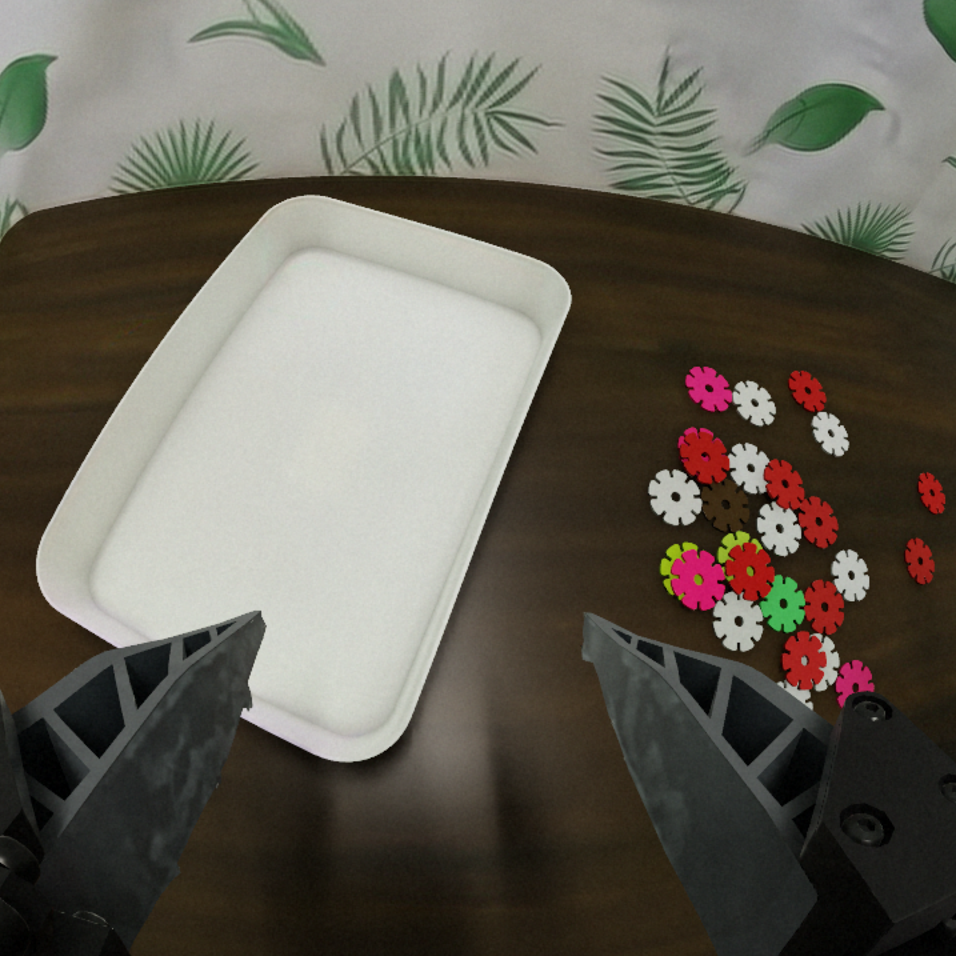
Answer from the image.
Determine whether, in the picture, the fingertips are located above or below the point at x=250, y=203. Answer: Below.
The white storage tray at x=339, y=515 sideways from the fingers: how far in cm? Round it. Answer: Left 4 cm.
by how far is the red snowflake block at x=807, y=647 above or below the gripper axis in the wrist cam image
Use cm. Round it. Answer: Down 8 cm.
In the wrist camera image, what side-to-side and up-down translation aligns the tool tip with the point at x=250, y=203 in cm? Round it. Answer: Left 12 cm and up 17 cm.
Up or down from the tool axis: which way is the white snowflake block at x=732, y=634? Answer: Down.
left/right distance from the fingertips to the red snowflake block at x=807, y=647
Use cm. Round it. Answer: Right 20 cm.
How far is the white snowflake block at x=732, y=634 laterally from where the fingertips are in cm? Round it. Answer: Right 16 cm.
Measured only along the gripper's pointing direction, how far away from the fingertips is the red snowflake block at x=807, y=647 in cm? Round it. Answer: 12 cm.
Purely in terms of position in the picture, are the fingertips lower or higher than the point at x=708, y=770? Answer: Higher.
